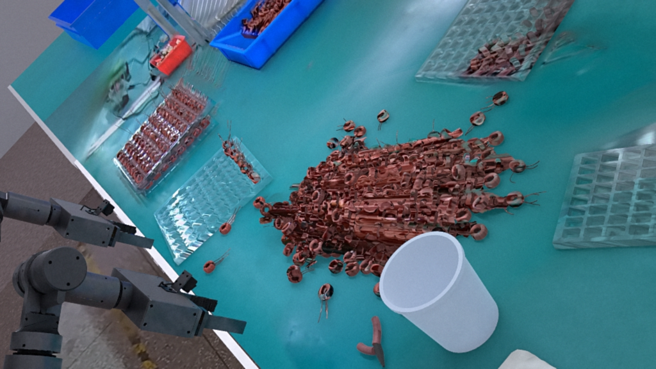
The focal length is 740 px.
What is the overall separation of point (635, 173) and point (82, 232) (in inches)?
36.95

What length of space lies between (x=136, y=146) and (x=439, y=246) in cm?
138.2

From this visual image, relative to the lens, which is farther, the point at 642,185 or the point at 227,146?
the point at 227,146

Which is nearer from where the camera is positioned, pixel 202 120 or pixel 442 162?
pixel 442 162

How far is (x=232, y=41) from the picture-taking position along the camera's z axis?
7.603ft

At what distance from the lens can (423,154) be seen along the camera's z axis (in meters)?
1.330

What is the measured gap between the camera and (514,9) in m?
1.514

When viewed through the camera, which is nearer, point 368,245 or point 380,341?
point 380,341

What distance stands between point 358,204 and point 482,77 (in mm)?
371

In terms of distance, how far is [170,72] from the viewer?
2.565 metres

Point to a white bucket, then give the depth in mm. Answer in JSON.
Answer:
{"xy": [430, 278], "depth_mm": 1081}

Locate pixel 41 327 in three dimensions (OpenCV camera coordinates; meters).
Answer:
(-0.366, 0.183, 0.946)

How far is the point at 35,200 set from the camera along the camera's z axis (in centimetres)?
135.9

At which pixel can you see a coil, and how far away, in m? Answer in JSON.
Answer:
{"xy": [329, 291], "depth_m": 1.280}

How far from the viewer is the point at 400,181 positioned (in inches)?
52.16

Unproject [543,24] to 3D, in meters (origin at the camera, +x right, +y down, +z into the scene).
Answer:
(0.410, -0.304, 1.405)

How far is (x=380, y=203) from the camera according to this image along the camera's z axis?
126.5 cm

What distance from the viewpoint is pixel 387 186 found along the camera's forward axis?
4.285 feet

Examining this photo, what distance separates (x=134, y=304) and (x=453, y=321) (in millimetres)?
448
